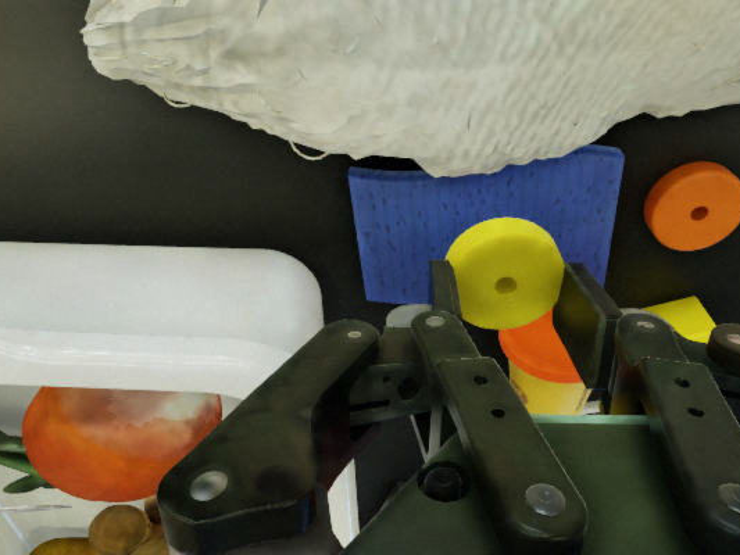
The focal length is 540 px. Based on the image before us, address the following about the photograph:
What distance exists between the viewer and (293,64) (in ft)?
0.539

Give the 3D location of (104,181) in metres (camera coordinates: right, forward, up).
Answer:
(-0.112, 0.236, 0.041)

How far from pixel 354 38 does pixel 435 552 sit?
5.47 inches

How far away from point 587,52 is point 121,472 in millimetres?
236

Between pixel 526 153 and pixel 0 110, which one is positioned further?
pixel 0 110

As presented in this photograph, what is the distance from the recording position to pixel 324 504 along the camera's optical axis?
0.086 metres

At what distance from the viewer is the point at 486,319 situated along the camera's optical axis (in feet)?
0.556

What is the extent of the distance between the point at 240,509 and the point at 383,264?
165 millimetres

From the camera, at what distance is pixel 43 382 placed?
156 mm

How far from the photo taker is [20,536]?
391 millimetres

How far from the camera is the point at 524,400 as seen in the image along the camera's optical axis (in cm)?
24.7

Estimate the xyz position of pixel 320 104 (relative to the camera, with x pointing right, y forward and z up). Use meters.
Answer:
(-0.016, 0.172, 0.055)

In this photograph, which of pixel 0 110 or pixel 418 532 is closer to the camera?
pixel 418 532

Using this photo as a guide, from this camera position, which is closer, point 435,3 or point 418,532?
point 418,532

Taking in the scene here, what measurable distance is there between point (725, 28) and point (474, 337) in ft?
0.535

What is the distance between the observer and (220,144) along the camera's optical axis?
0.222m

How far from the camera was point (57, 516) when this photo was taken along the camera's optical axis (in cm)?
38.7

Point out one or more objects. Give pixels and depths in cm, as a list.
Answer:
- orange disc [689, 212]: 21.1 cm
- yellow disc [529, 268]: 15.7 cm
